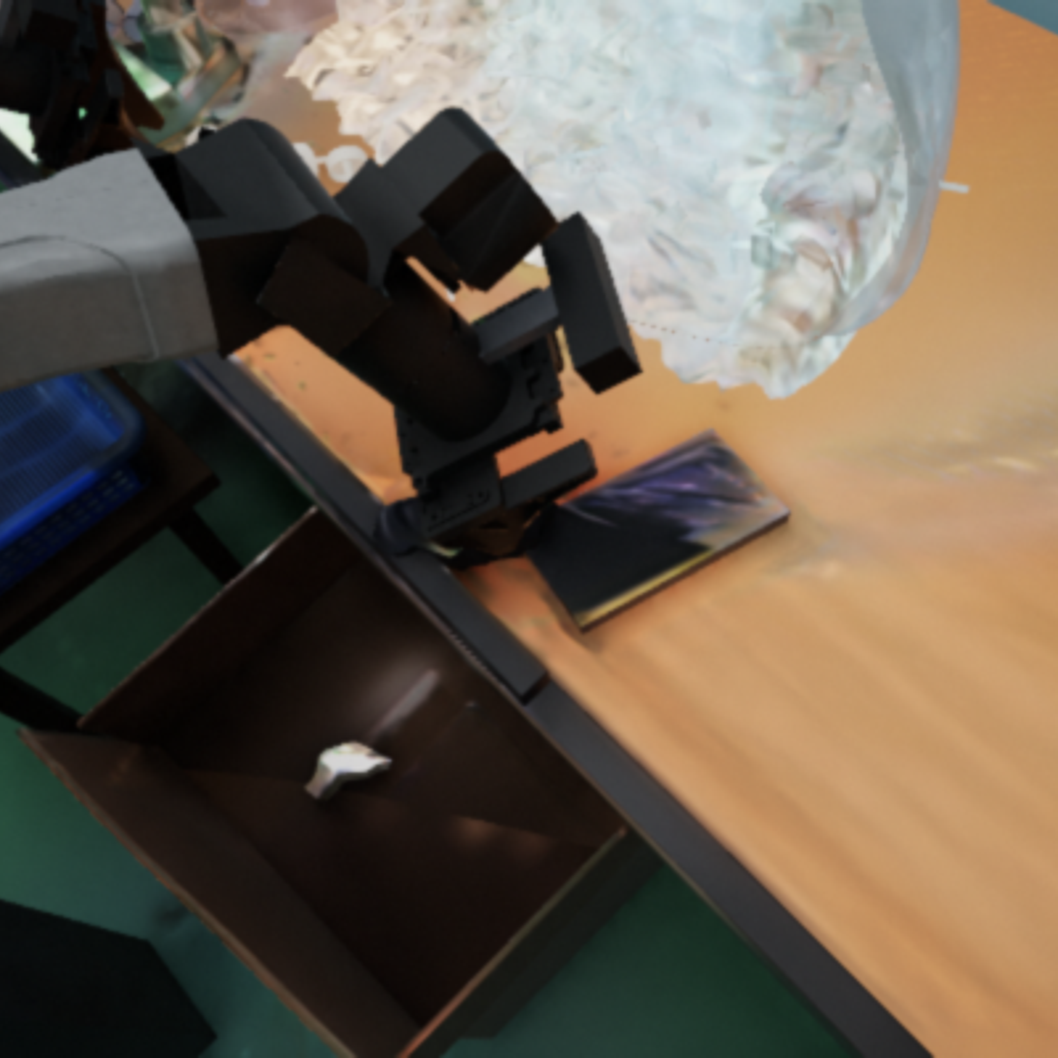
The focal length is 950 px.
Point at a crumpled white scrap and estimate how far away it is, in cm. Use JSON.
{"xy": [342, 763], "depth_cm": 77.7}
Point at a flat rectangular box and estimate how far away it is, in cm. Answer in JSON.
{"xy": [651, 548], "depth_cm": 60.8}
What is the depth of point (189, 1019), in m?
1.008
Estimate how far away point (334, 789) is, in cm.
78.4
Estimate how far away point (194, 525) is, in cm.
96.9
